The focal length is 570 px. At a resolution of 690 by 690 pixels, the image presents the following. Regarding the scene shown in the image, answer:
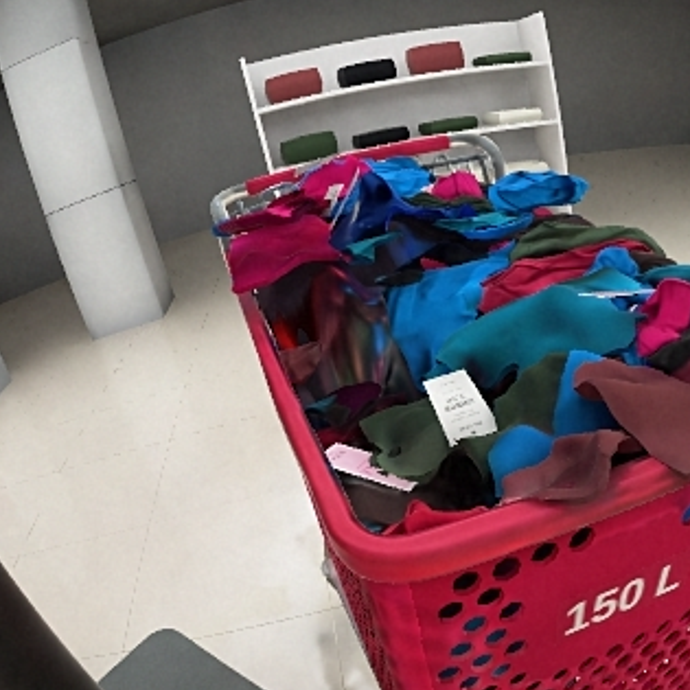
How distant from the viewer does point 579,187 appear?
2.635ft

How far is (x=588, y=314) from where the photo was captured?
0.501m

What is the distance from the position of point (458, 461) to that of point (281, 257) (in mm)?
351

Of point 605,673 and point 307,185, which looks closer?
point 605,673

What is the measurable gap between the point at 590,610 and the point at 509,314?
0.295m

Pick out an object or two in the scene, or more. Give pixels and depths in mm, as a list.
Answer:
- red shopping cart (651,583): 377 mm
- maroon garment (675,426): 348 mm
- teal garment (493,338): 545 mm
- magenta garment (272,246): 707 mm

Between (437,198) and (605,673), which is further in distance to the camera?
(437,198)

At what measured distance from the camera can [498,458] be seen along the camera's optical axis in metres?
0.417

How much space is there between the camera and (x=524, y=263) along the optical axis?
2.068ft

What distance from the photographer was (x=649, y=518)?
13.87 inches

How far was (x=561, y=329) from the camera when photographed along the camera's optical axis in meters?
0.513

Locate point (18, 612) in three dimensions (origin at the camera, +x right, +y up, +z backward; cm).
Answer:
(-39.3, -30.0, -54.9)

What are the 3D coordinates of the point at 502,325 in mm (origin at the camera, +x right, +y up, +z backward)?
(154, 22, -550)

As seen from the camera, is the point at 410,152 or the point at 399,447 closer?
the point at 399,447

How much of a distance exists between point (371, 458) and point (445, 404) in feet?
0.279

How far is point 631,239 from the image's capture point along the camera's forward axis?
64.2cm

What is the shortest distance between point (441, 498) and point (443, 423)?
0.070 meters

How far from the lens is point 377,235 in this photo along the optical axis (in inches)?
28.16
